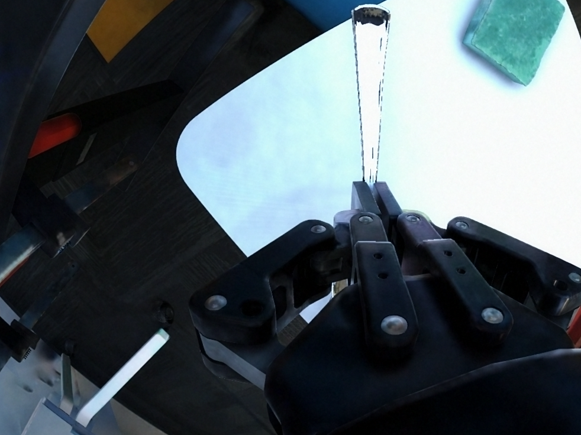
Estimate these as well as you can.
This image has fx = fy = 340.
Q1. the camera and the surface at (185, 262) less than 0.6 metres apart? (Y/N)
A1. N

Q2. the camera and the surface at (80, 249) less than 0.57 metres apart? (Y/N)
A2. N

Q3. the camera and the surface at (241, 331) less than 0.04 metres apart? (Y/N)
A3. N

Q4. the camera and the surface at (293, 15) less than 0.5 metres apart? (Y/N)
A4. N

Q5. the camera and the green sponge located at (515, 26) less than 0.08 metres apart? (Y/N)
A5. N

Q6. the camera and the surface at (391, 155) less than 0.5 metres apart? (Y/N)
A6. Y

